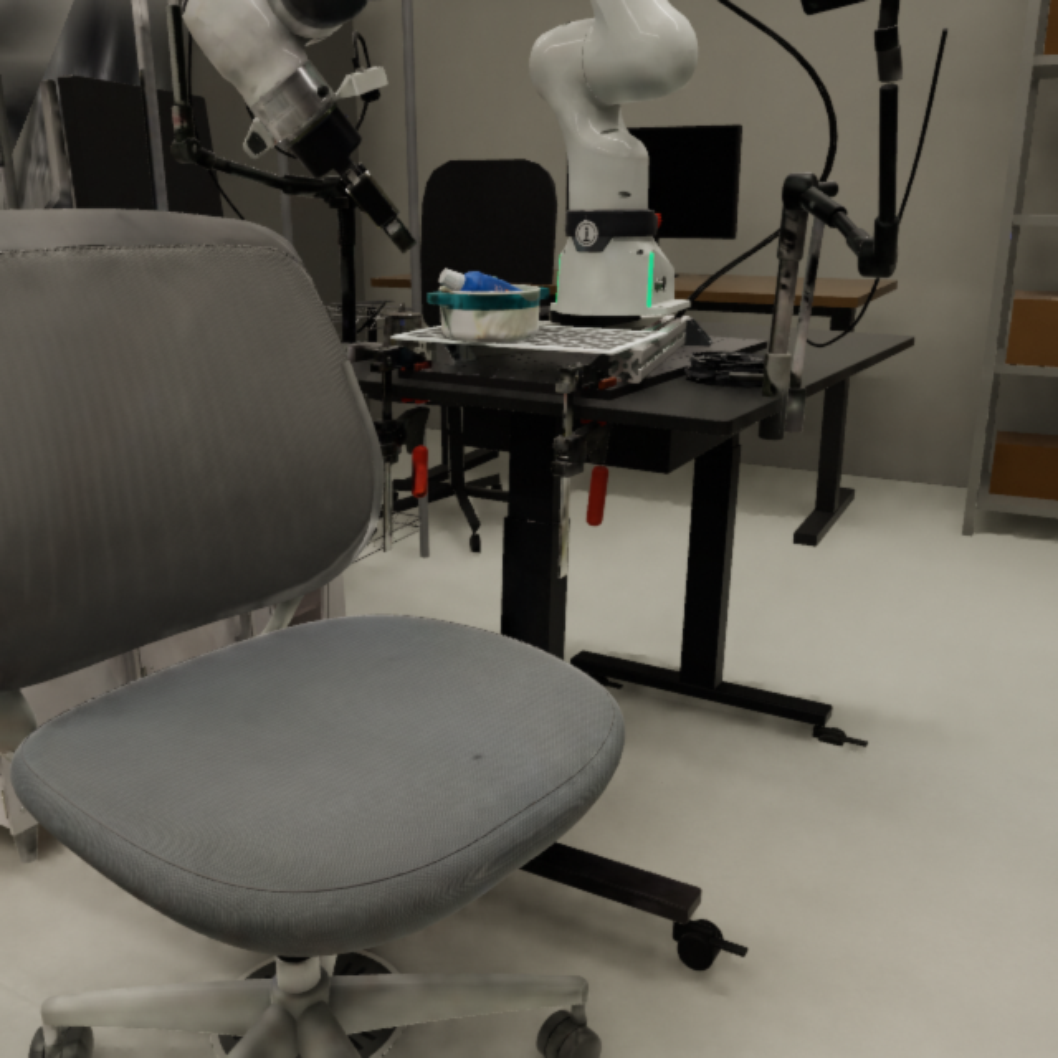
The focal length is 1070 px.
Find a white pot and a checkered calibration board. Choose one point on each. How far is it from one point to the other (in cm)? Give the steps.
White pot: pixel (473, 313), depth ≈ 127.9 cm
Checkered calibration board: pixel (612, 344), depth ≈ 128.7 cm
Offset across the image ≈ 17.0 cm
Depth offset = 128.7 - 127.9 = 0.8 cm
Straight-line distance = sqrt(offset across the image^2 + depth offset^2) = sqrt(17.0^2 + 0.8^2) = 17.0 cm
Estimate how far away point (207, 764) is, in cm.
89.3
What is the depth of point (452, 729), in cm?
94.2
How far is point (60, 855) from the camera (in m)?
1.713
